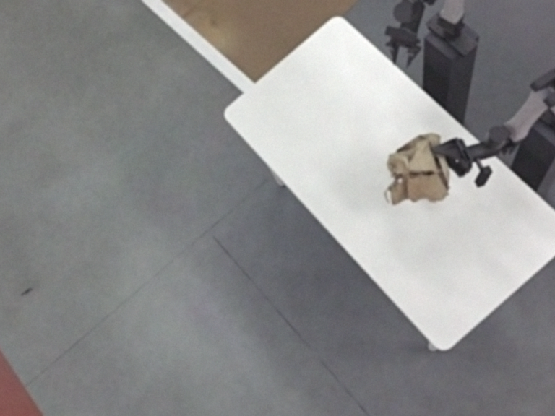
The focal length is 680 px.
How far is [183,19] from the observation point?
3.734 metres

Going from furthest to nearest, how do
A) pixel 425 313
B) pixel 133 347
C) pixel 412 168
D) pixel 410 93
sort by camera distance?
pixel 133 347 > pixel 410 93 > pixel 425 313 > pixel 412 168

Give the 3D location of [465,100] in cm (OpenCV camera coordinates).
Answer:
(82.6, -47.1, 302.4)

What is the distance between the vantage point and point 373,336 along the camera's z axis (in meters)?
3.062

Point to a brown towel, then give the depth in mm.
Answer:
[422, 184], 2129 mm

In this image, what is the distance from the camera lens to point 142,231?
342.4cm

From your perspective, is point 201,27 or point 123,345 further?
point 201,27

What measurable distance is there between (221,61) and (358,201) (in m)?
1.520

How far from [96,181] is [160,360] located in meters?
1.004

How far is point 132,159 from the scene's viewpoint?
3552 millimetres

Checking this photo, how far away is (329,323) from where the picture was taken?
122.59 inches

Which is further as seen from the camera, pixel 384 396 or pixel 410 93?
pixel 384 396

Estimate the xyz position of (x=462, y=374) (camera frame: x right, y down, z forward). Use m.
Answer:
(0.790, 0.713, 2.946)

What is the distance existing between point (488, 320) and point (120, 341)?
170.7 cm

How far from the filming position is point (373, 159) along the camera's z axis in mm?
2460

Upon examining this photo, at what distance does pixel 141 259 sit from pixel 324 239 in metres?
0.918

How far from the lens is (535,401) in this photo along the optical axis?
286.2 cm

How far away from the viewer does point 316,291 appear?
124.74 inches
